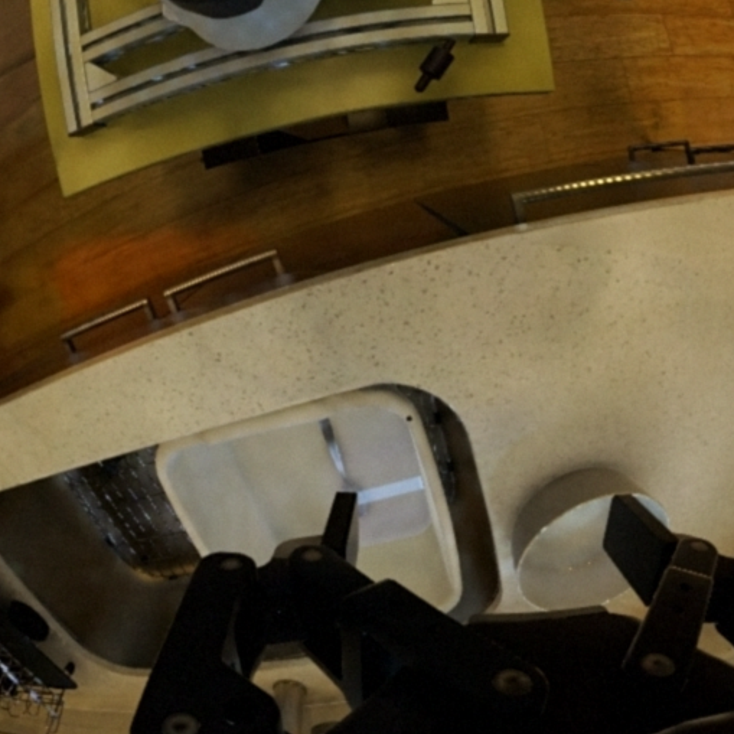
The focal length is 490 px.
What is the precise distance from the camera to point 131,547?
2.701 ft

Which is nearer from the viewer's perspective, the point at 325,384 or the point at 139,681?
the point at 325,384

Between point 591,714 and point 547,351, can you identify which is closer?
point 591,714

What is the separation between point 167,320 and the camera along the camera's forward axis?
577 mm

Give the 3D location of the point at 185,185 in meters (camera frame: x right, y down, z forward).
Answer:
(-0.497, -0.495, 1.203)

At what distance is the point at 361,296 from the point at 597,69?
3.911ft

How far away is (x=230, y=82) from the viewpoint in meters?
0.47

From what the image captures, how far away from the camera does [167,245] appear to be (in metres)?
1.27

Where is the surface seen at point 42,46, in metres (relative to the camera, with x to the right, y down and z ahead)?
(-0.411, -0.403, 0.424)

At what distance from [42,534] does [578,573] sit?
82.5 centimetres

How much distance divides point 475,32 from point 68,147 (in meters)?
0.48

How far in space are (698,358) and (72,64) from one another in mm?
760

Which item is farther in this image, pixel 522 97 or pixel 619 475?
pixel 522 97

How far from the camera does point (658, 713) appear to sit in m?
0.05

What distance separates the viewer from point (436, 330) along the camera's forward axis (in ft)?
1.35

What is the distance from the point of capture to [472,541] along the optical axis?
0.70 m

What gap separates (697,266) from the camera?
0.38 metres

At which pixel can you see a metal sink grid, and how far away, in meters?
(144, 561), 0.814 meters
